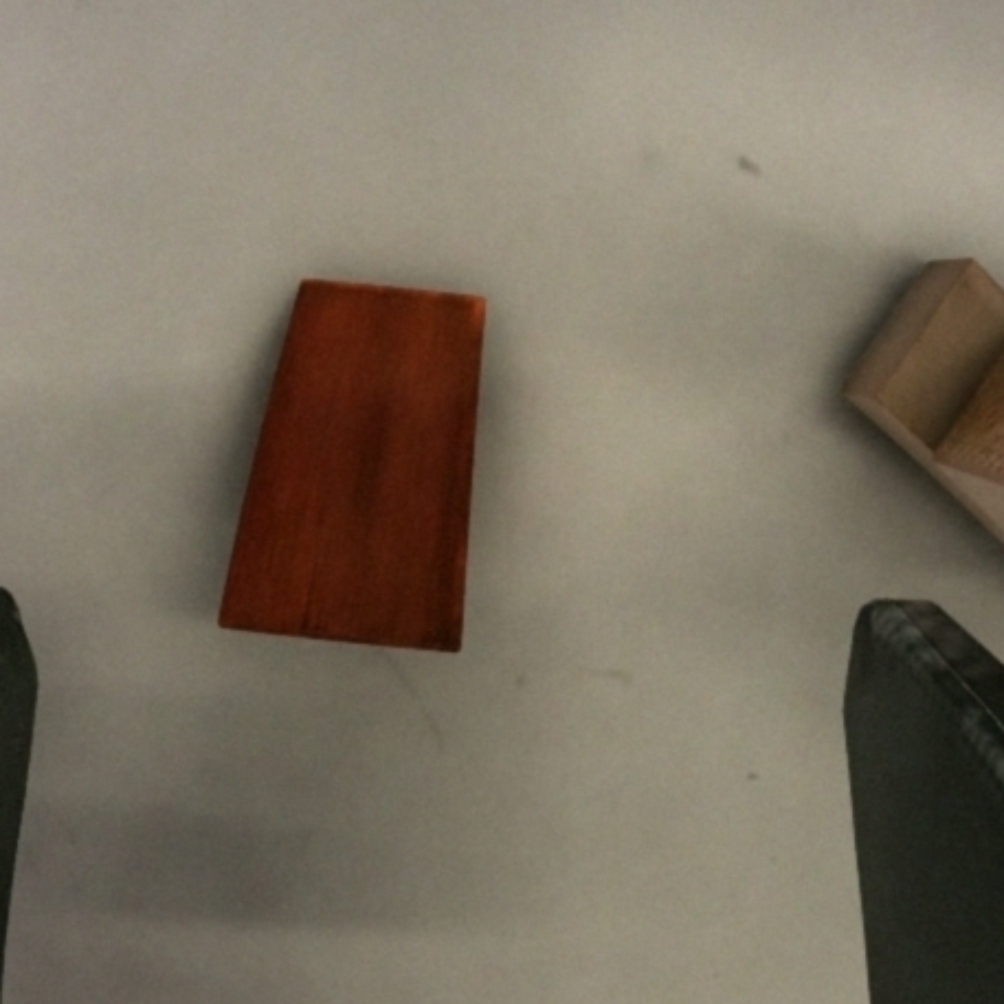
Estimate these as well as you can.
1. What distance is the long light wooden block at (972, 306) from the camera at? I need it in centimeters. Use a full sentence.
The long light wooden block at (972, 306) is at a depth of 12.8 cm.
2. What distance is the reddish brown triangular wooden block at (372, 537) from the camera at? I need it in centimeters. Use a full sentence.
The reddish brown triangular wooden block at (372, 537) is at a depth of 10.6 cm.
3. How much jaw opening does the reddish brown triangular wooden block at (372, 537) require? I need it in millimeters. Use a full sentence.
In reality, the reddish brown triangular wooden block at (372, 537) is 29 mm wide.
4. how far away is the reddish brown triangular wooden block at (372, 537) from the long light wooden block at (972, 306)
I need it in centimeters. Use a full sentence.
The straight-line distance between the long light wooden block at (972, 306) and the reddish brown triangular wooden block at (372, 537) is 10.1 cm.
